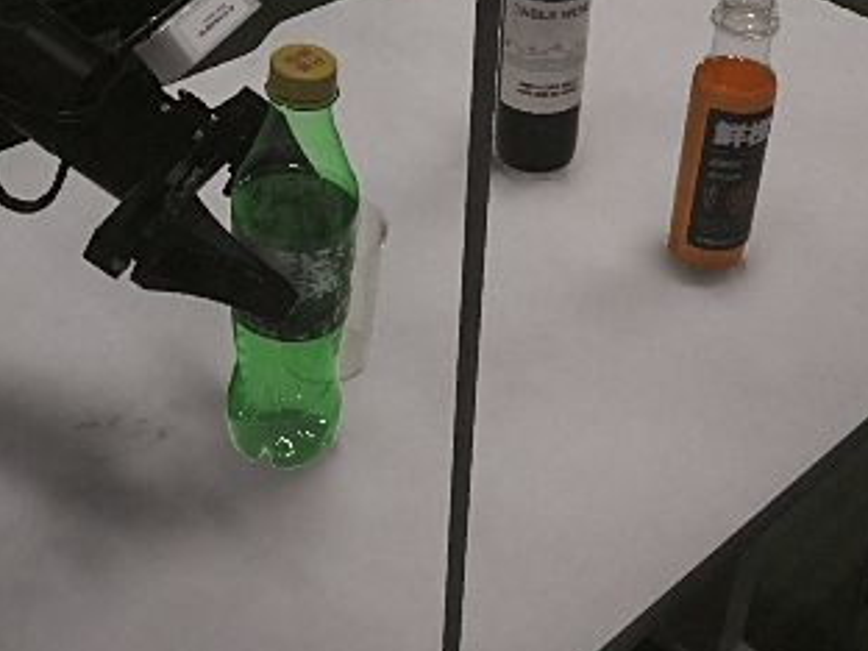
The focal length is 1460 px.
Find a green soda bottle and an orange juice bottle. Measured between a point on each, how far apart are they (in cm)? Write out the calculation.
Green soda bottle: at (299, 207), depth ≈ 67.3 cm
Orange juice bottle: at (721, 229), depth ≈ 93.8 cm
Difference in the image plane ≈ 23.1 cm
Depth difference = 93.8 - 67.3 = 26.5 cm
Distance = √(difference in the image plane² + depth difference²) = √(23.1² + 26.5²) = 35.2 cm
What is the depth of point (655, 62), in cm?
118.2
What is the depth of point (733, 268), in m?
0.965
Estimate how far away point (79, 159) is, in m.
0.698
